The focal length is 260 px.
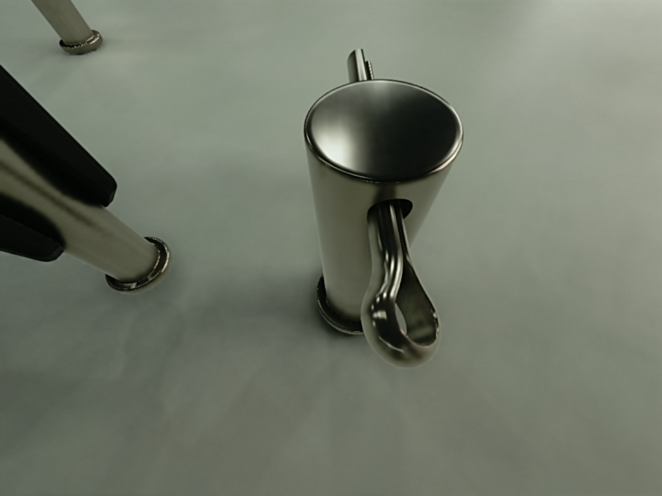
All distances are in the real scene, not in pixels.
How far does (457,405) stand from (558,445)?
25 mm

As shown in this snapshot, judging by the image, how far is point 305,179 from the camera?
0.372ft

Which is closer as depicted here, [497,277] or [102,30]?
[497,277]

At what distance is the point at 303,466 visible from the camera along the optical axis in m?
0.07

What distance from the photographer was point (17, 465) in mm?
68

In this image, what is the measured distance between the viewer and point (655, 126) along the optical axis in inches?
4.84

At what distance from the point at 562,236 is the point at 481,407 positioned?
0.228ft

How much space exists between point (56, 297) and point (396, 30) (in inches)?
9.08

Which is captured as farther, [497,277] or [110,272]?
[497,277]

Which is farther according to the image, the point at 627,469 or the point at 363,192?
the point at 627,469

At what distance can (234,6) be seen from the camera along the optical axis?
0.662ft

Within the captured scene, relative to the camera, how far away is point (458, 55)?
15.8cm

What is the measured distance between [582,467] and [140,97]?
234 millimetres

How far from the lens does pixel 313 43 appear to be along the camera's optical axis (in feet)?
0.56

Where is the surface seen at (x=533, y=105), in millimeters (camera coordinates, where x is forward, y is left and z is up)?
(133, -103, 73)

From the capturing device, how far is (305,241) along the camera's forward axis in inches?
3.87

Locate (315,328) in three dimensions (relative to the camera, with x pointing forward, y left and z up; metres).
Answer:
(0.083, 0.005, -0.026)
